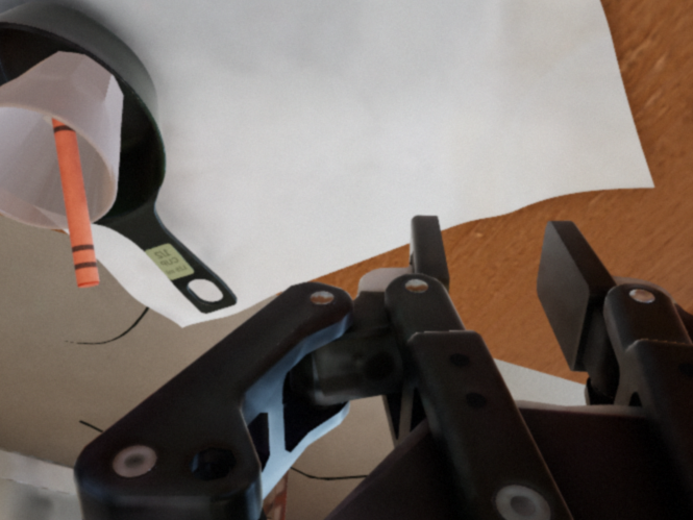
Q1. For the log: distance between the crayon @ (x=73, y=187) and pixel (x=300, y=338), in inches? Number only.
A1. 6.8

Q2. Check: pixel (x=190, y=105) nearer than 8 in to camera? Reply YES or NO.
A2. NO.

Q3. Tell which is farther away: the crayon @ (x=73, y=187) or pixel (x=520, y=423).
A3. crayon @ (x=73, y=187)

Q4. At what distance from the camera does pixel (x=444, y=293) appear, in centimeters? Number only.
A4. 12.0

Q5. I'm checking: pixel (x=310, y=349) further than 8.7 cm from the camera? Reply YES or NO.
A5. YES.

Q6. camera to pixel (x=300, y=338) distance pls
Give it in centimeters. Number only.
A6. 10.8

